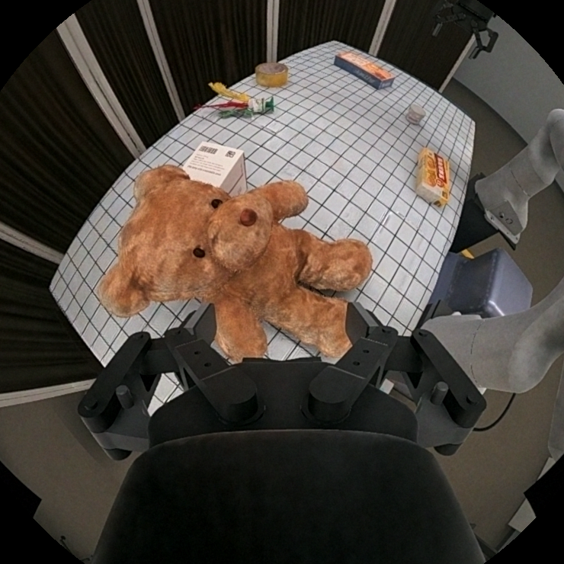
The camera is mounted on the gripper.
Looking at this photo, would you say the yellow tape roll at (273, 70) is nearer to the camera than pixel (414, 277)? Reply YES or NO.
NO
please estimate depth for pixel (522, 354)
(Unit: millimeters)
162 millimeters.
For this image, is the yellow snack box at (438, 174) less than 850 millimeters away from the camera? Reply YES or NO.
YES
Depth estimate for the teddy bear at (247, 263), please. (Unit: millimeters)
About 211 millimeters.
Which has the larger depth value, pixel (206, 437) or pixel (523, 354)?
It's pixel (523, 354).
Estimate the distance from the camera to pixel (386, 230). (Unit: millimeters)
I'd say 434 millimeters.
Let me know the depth of pixel (103, 358). (Unit: millimeters)
Roughly 355 millimeters.
Give me the range from the camera to pixel (379, 36). (Unit: millimeters)
The depth is 725 millimeters.
